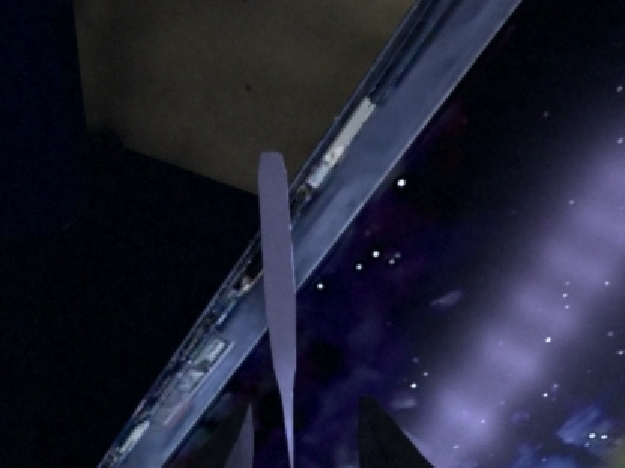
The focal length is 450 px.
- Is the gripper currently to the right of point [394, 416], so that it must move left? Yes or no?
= No
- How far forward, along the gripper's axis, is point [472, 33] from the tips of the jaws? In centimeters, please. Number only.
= 4.4
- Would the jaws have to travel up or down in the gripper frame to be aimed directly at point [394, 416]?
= down
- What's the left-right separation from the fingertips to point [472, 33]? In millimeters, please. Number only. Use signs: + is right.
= +43
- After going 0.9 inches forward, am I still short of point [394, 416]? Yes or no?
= Yes
